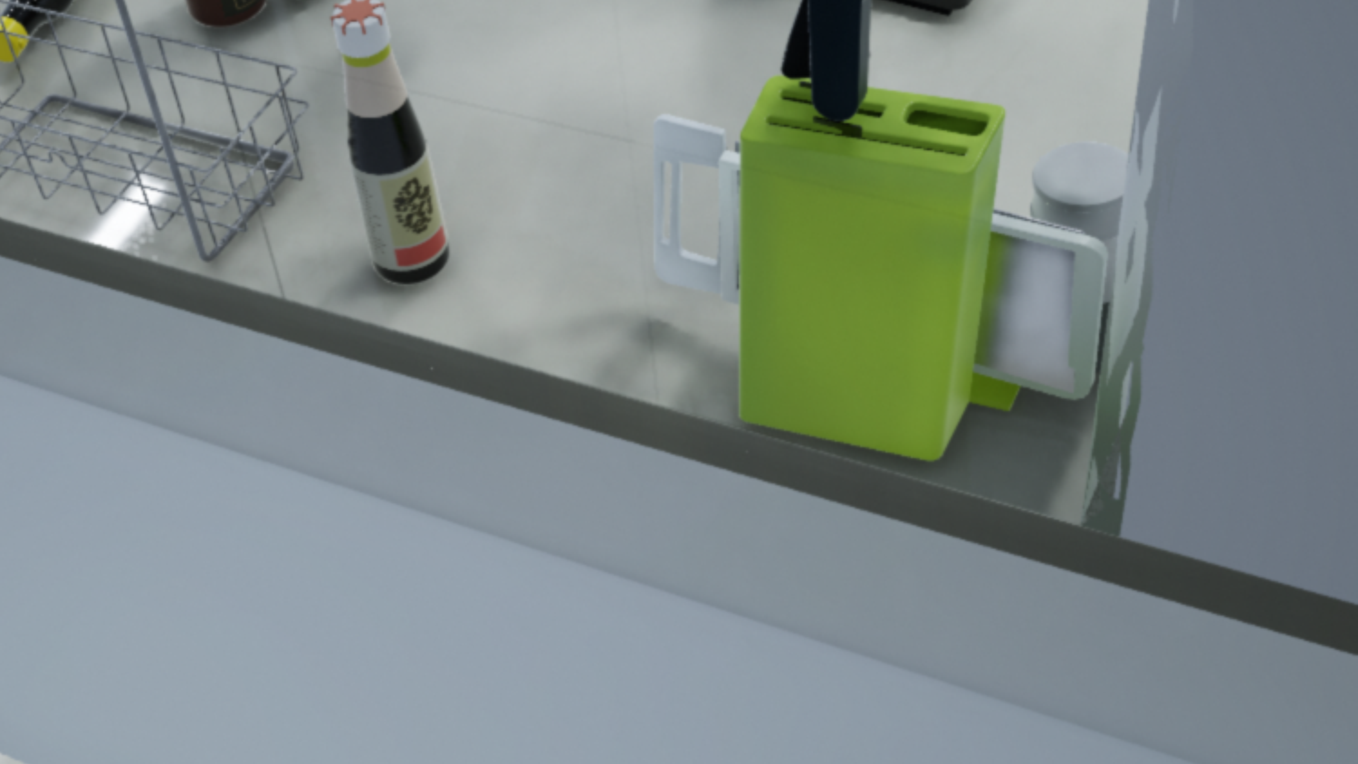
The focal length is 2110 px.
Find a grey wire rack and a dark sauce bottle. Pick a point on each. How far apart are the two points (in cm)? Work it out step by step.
Grey wire rack: pixel (174, 163), depth ~ 125.7 cm
Dark sauce bottle: pixel (397, 160), depth ~ 121.0 cm
Offset in the image plane ~ 13.4 cm
Depth offset = 125.7 - 121.0 = 4.7 cm
Straight-line distance = sqrt(offset in the image plane**2 + depth offset**2) = sqrt(13.4**2 + 4.7**2) = 14.2 cm
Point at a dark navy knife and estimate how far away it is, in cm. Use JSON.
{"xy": [841, 82], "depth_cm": 97.0}
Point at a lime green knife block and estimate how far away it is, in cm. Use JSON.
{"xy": [817, 277], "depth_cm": 105.4}
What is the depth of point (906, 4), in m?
1.388
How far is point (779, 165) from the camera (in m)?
1.009
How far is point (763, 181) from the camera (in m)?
1.021
